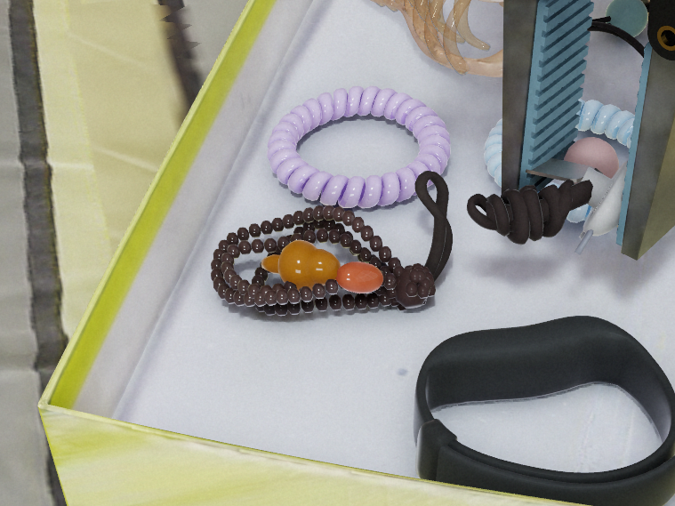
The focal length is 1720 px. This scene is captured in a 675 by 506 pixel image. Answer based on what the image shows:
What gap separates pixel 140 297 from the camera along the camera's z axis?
442 millimetres

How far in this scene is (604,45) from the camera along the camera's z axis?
0.566 m

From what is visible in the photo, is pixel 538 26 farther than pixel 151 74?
No

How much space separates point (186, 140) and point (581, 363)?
0.125 meters

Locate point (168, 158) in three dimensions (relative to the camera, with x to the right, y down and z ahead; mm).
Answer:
(-45, -25, 458)

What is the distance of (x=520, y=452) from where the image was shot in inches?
16.49

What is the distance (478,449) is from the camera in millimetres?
419

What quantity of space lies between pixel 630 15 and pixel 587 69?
2.4cm

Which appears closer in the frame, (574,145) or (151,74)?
(574,145)

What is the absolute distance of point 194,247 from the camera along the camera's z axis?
480 mm

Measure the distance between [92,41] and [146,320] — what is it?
15.3 cm

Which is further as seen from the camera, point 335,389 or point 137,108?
point 137,108

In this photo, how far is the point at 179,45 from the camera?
56.7cm

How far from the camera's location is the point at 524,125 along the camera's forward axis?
0.431 m

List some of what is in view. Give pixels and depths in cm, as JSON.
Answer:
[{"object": "dark brown bead bracelet", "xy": [319, 270], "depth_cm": 44.1}, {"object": "purple coil hair tie", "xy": [380, 193], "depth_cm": 48.9}, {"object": "black fitness band", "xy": [581, 357], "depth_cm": 42.7}]

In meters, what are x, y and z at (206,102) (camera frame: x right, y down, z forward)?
(-0.037, -0.042, 0.485)

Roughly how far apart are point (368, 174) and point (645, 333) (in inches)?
3.96

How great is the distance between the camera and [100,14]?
58.1 cm
